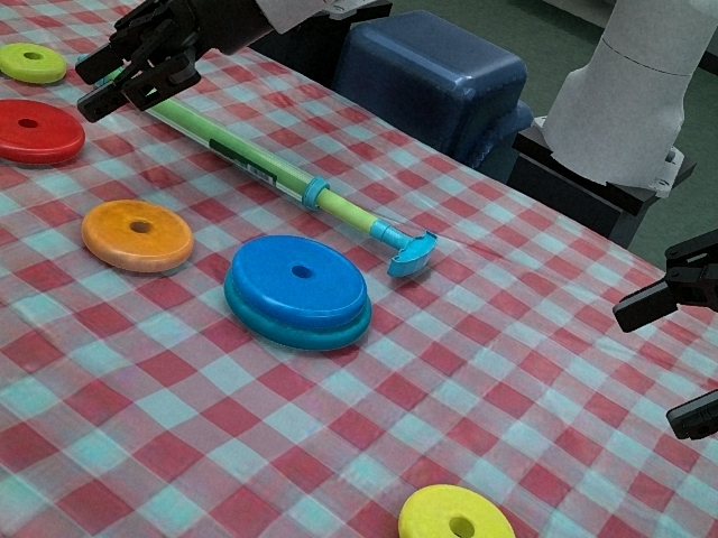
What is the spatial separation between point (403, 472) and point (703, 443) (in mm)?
276

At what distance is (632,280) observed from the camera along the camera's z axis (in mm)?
956

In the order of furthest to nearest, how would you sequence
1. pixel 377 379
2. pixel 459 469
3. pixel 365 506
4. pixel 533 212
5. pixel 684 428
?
pixel 533 212, pixel 377 379, pixel 459 469, pixel 365 506, pixel 684 428

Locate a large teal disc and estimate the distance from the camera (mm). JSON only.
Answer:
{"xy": [339, 333], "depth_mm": 717}

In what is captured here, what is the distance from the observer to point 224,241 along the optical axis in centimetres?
80.6

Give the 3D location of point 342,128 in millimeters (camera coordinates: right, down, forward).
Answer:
(-18, -155, 1053)

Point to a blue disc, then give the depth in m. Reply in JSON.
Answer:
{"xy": [311, 279], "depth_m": 0.737}

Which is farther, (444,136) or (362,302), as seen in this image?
(444,136)

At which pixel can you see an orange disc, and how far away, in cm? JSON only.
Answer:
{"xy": [118, 241], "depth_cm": 73.3}

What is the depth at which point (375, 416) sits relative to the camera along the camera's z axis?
67.7 cm

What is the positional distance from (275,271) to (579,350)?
0.911 feet

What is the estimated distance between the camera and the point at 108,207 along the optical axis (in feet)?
2.51

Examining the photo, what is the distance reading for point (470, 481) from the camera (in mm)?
649

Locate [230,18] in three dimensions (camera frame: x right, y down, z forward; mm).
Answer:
(-102, -199, 759)

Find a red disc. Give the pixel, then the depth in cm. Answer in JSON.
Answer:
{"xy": [24, 126], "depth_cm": 84.8}

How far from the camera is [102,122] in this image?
0.91m

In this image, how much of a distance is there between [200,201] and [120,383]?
25.9 centimetres

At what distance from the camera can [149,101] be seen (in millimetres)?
763

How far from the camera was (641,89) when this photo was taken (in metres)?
1.05

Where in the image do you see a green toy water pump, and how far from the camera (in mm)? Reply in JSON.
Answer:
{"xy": [221, 135], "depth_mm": 902}

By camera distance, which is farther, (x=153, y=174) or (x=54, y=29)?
(x=54, y=29)

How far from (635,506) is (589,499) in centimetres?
3.6

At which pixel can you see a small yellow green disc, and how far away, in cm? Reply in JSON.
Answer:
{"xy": [29, 57], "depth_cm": 95.6}
